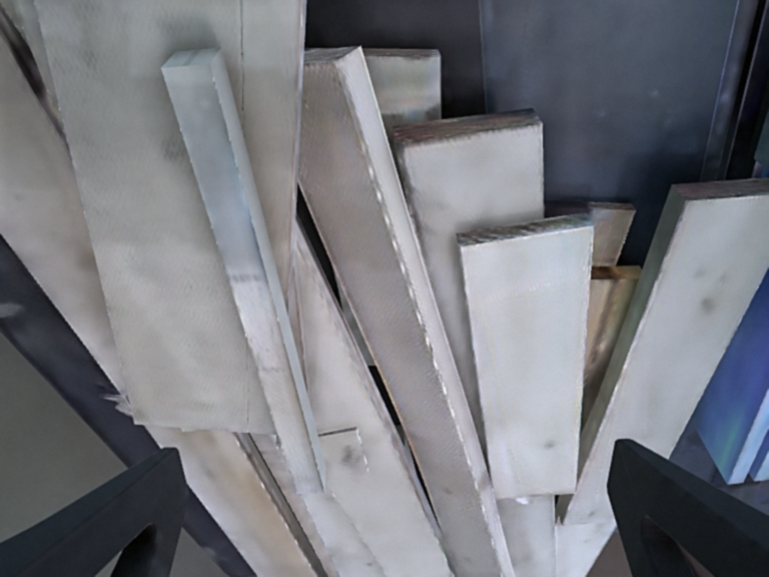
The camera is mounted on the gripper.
Judging by the wrist camera, the tool tip reaches alignment with the long pale board near [392, 537] by moving down.
Lining my fingers up with the short pale board near [551, 260] takes a sideways move of 7.7 centimeters right.
To line up with pixel [18, 169], the gripper must shift left.
Lining my fingers up with pixel [371, 220] takes a sideways move of 0.9 centimeters left.
